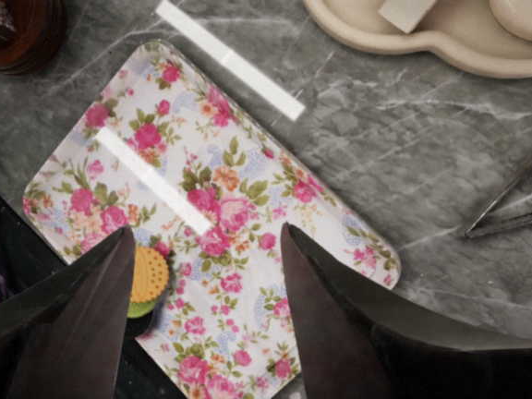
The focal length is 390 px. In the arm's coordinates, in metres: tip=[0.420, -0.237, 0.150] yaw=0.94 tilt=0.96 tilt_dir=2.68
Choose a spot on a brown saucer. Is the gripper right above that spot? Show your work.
Brown saucer: at (59, 36)
Spot straight below the gripper: (271, 200)
Error right in the image ≈ -0.202 m
Error up in the image ≈ 0.165 m
Image right, in the arm's axes = (cos(yaw), sin(yaw)) = (cos(0.94), sin(0.94)) = (0.590, 0.808)
Image up, in the arm's axes = (-sin(yaw), cos(yaw)) = (-0.808, 0.590)
Move = error right × image right + error up × image up = -0.202 × (0.590, 0.808) + 0.165 × (-0.808, 0.590) = (-0.253, -0.066) m
Goal = tip + move = (0.420, -0.237) + (-0.253, -0.066) = (0.167, -0.303) m
Distance to move = √((-0.253)² + (-0.066)²) = 0.261 m
Lined up (within 0.02 m)? 0.261 ≥ 0.02, so no
